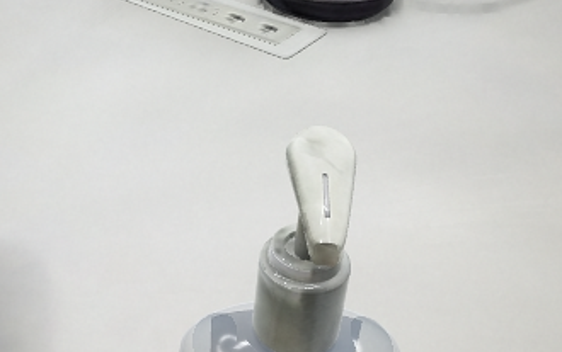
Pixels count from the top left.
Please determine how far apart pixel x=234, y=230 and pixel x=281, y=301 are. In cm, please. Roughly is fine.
Approximately 22 cm.
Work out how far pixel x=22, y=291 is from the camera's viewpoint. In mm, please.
Approximately 358 mm.
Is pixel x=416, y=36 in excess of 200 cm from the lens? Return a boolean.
False
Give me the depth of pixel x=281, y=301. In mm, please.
Approximately 190 mm.
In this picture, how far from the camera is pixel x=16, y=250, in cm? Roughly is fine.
Approximately 38 cm.
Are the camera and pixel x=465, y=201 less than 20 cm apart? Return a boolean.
False
